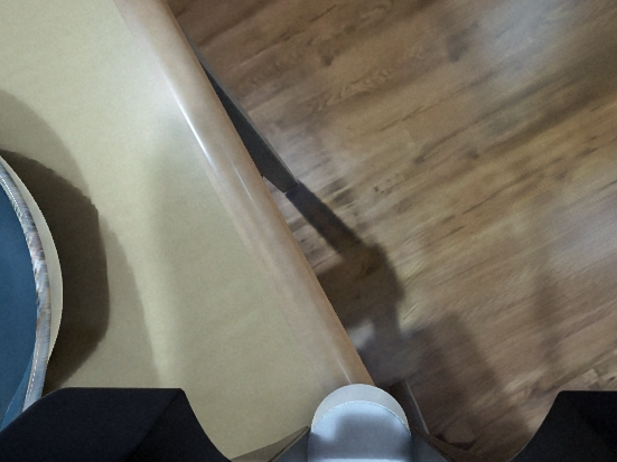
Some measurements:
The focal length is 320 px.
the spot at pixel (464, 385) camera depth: 82.3 centimetres
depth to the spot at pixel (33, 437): 4.0 centimetres
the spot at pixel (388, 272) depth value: 88.4 centimetres
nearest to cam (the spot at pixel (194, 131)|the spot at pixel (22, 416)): The spot at pixel (22, 416)
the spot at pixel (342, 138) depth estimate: 93.7 centimetres
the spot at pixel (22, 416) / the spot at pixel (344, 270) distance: 87.8 centimetres
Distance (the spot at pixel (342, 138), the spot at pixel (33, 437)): 95.2 centimetres
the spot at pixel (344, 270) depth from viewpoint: 90.4 centimetres
